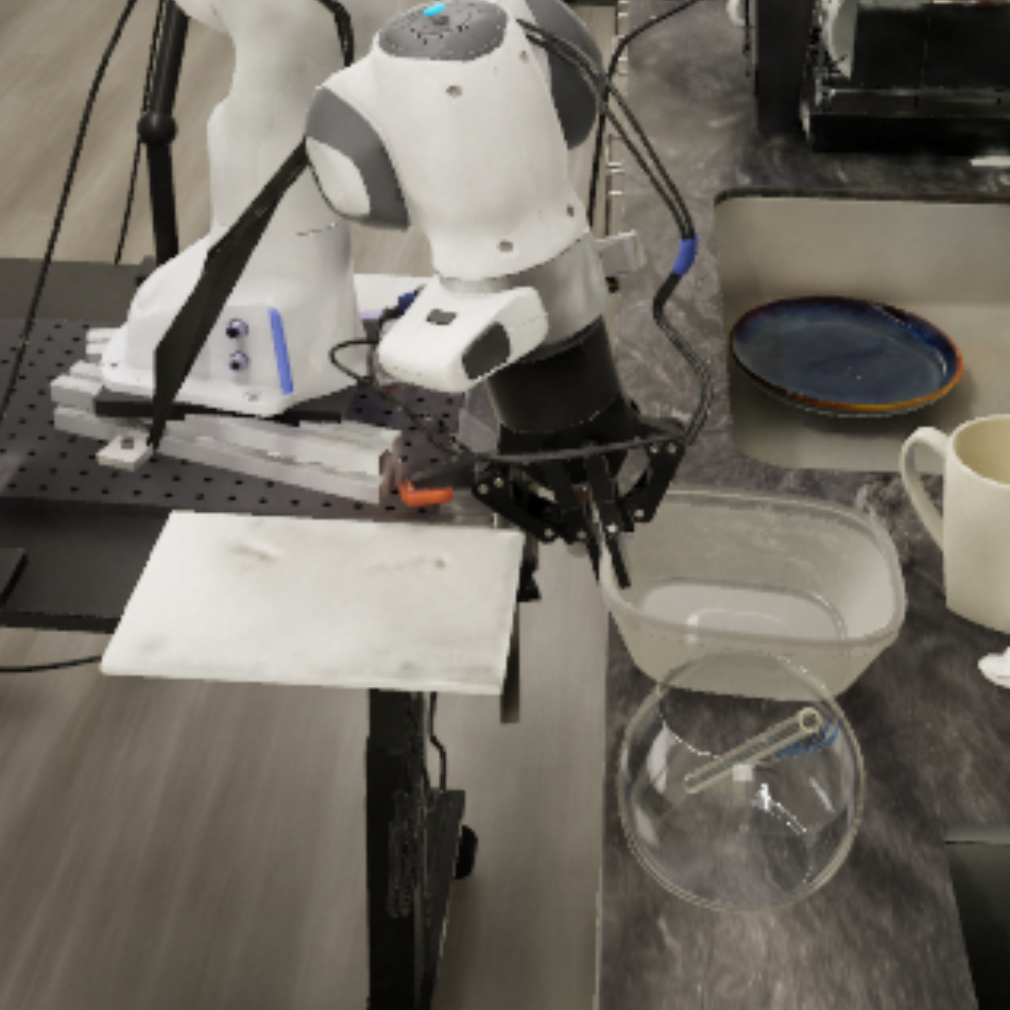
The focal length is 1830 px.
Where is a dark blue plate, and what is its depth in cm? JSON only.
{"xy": [782, 336], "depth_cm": 176.0}
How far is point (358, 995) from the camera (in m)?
1.976
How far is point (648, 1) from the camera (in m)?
2.316
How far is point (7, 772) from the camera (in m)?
2.287
